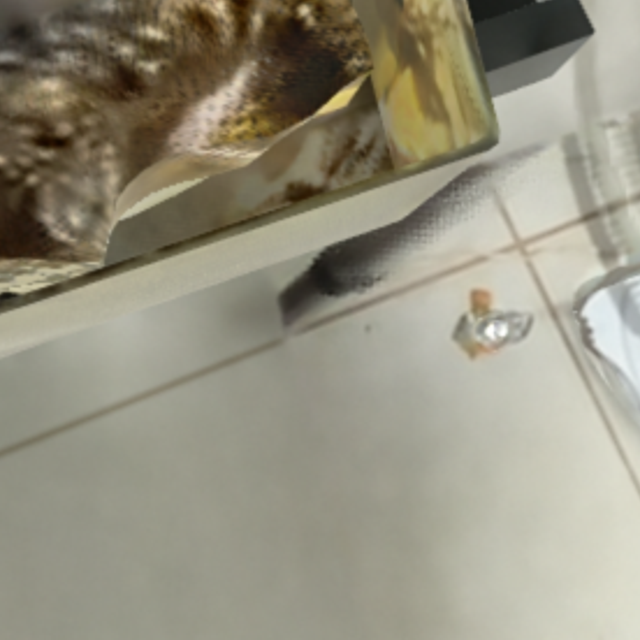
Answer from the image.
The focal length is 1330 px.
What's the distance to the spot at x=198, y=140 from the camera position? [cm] 21.8 centimeters.
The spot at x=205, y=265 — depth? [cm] 24.8 centimeters.
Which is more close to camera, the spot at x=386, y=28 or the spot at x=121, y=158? The spot at x=121, y=158.
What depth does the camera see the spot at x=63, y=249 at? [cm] 22.0 centimeters.
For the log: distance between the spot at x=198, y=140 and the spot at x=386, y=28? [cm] 7.7 centimeters.
